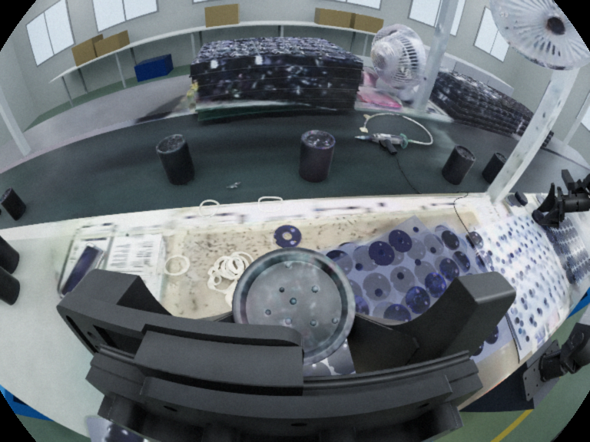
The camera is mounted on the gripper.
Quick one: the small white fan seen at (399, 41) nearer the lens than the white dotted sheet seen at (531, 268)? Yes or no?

No

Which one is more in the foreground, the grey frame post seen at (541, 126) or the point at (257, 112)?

grey frame post seen at (541, 126)

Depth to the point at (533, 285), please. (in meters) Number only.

0.336

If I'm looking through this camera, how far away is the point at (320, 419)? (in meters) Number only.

0.024

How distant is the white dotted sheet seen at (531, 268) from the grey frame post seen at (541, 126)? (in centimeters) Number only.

34.6

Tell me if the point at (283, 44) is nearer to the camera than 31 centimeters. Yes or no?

No

